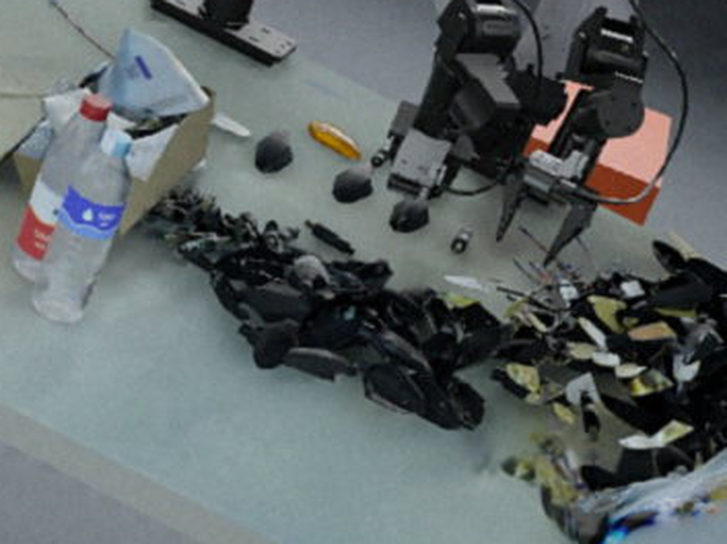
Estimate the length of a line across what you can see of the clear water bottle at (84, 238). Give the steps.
True size ~ 6.2 cm
Edges: (53, 227), (109, 247)
Size in the image = sqrt((109 - 53)**2 + (247 - 227)**2) = 59 px
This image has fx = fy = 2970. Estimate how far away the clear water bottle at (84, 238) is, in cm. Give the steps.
Distance from the camera = focal length * true size / size in the image = 2970 * 6.2 / 59 = 312.1 cm
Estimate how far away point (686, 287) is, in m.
3.392
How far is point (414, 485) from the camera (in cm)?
310.0
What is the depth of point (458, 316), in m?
3.391
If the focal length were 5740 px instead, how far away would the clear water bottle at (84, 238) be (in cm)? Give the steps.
Distance from the camera = focal length * true size / size in the image = 5740 * 6.2 / 59 = 603.2 cm
